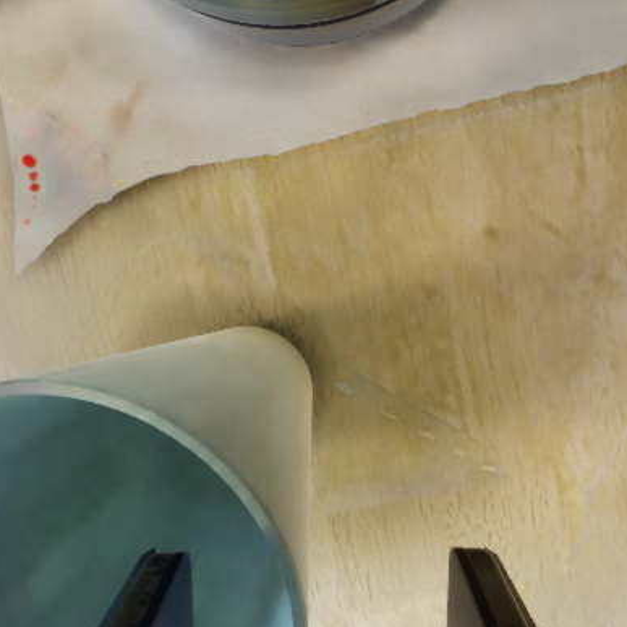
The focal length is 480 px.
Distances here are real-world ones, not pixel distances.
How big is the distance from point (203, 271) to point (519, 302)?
131mm

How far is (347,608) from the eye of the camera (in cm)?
22.4

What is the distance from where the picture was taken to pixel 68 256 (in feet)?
0.696

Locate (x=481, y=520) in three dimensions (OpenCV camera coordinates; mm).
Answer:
(74, 88, 208)

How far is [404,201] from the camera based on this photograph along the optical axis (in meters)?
0.189

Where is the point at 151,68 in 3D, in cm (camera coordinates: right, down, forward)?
(-6.4, -9.9, 19.1)

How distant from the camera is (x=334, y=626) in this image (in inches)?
8.91

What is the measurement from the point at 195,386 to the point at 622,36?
19.1 cm

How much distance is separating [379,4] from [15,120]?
5.96 inches

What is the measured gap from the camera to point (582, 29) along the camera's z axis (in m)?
0.167

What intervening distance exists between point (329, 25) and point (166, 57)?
3.19 inches

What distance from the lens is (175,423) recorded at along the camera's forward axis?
0.078 m

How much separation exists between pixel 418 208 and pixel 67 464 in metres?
0.149

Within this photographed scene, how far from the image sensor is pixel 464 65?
17.5 centimetres

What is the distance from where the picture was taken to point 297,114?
0.187 meters

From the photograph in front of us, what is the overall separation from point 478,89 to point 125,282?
16.4cm

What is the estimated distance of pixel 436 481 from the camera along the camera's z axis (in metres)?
0.207

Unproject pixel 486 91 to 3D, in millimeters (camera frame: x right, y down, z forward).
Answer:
(66, -85, 175)
